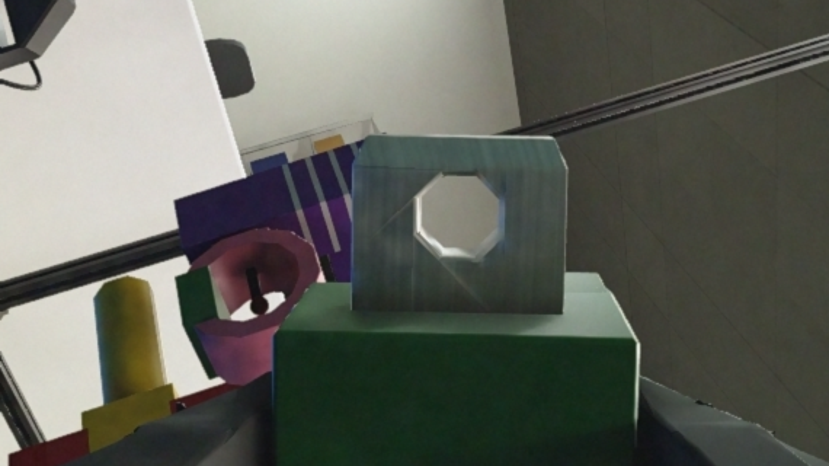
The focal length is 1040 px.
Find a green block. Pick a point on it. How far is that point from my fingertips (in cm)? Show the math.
Where the fingertips would meet: pixel (453, 395), depth ≈ 15.7 cm
Green block: pixel (540, 383), depth ≈ 13.4 cm
Ahead = object depth - fingertip depth = 13.4 - 15.7 = -2.3 cm
Right of the fingertips ≈ 1.1 cm
Down from the fingertips ≈ -0.7 cm
Straight-line distance = √(ahead² + right² + down²) = √((-2.3)² + 1.1² + (-0.7)²) = 2.6 cm
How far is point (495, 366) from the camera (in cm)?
13.4
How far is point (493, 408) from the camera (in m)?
0.135
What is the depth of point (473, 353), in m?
0.134
